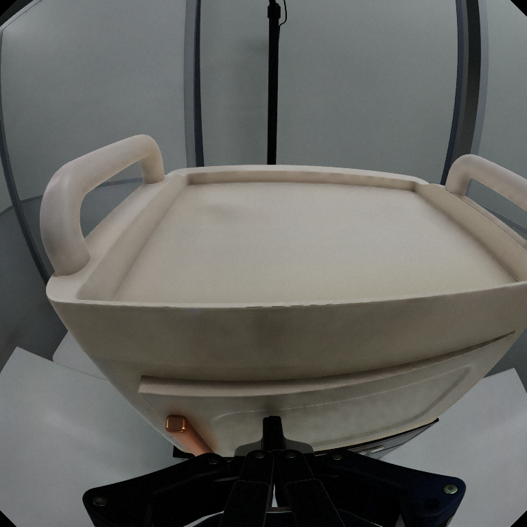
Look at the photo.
Operator: how far do my fingers have to go to hit the spot at pixel (181, 269), each way
a) 5.4 cm to the right / 9.6 cm up / 0.7 cm forward
b) 5.4 cm to the right / 9.6 cm down / 0.7 cm forward
c) 5.4 cm to the left / 9.6 cm up / 0.7 cm forward
d) 5.4 cm to the left / 9.6 cm down / 0.7 cm forward
Robot: c
Operator: how far ahead of the gripper tips is the spot at pixel (222, 242) along its axis
a) 4.5 cm
b) 10.7 cm
c) 7.0 cm
d) 3.0 cm
Robot: d
Operator: Measure how far the spot at pixel (482, 250) is from the gripper's fingertips.
a) 41.2 cm
b) 12.8 cm
c) 23.0 cm
d) 73.9 cm
Robot: c
